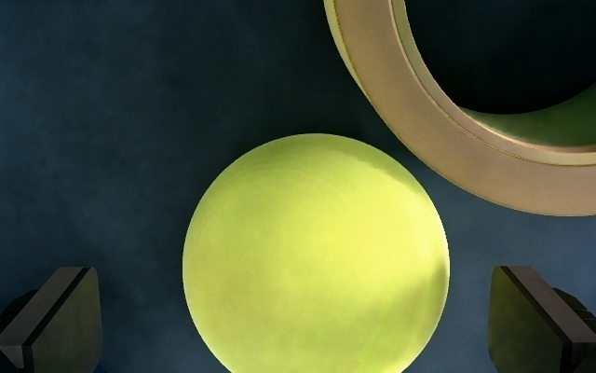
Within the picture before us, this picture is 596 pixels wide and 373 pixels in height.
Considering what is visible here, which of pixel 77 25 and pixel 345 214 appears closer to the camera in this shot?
pixel 345 214

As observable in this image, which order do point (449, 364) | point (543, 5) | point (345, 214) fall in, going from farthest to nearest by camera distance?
point (449, 364) → point (543, 5) → point (345, 214)

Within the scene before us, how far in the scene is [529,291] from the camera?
127mm

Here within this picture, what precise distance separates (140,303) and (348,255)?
0.09 metres

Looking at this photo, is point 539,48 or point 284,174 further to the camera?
point 539,48

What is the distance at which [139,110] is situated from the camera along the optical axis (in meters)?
0.19

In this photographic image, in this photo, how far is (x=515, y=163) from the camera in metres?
0.14

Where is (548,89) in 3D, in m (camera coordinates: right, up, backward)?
(0.070, 0.027, -0.185)

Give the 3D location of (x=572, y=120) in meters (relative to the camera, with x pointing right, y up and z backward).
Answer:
(0.069, 0.017, -0.167)

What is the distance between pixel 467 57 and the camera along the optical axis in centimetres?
18.3

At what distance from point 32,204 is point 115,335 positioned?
0.05 meters

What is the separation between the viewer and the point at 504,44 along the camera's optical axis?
0.18 meters

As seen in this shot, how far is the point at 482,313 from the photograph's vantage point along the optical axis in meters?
0.20

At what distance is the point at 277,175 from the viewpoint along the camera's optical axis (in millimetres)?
142

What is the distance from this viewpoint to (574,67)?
0.602 feet

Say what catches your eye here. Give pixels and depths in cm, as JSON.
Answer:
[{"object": "bright yellow ball", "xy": [325, 207], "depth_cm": 13.6}, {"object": "yellow tape roll", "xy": [527, 161], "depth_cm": 14.0}]

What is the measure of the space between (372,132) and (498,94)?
0.121 feet

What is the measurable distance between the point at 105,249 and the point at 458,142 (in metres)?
0.11
